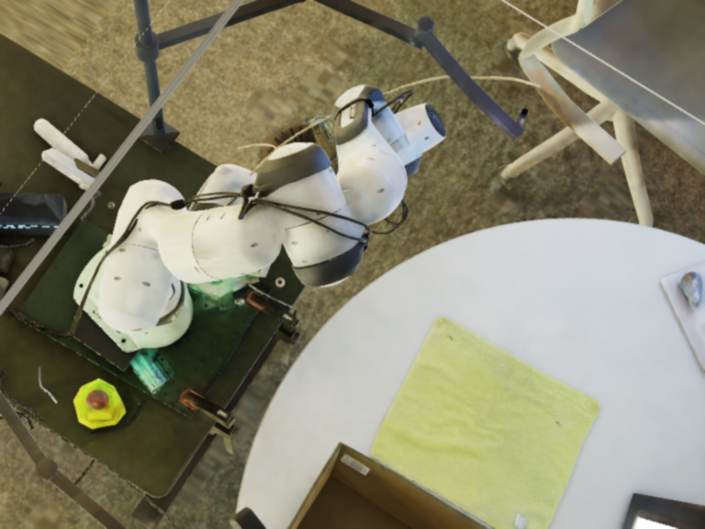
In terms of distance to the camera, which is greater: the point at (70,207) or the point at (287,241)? The point at (70,207).
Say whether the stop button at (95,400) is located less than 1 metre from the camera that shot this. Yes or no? No.
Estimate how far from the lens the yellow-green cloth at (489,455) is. 2.49 metres.
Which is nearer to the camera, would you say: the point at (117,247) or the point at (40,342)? The point at (117,247).
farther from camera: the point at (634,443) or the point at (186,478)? The point at (186,478).
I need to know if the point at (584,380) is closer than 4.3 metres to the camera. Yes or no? Yes.
